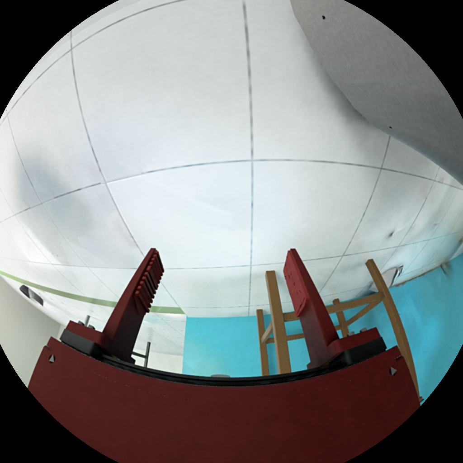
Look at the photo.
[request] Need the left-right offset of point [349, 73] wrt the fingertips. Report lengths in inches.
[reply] right: 7.0 inches
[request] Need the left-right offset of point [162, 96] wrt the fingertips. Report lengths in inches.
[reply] left: 5.3 inches
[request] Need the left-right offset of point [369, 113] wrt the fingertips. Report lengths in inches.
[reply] right: 9.9 inches
